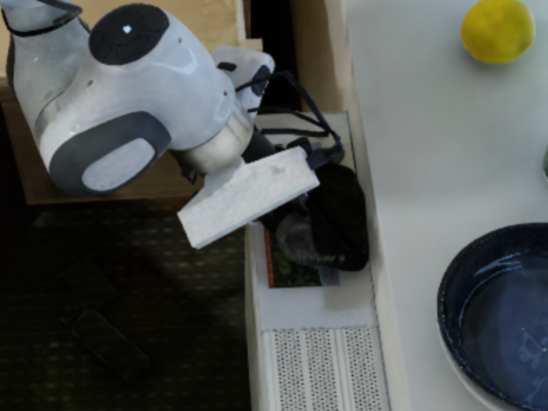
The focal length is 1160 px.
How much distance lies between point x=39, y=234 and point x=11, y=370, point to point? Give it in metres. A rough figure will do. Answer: 0.3
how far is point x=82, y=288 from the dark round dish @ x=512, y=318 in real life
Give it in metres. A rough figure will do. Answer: 1.1
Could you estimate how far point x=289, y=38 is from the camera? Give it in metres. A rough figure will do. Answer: 2.2
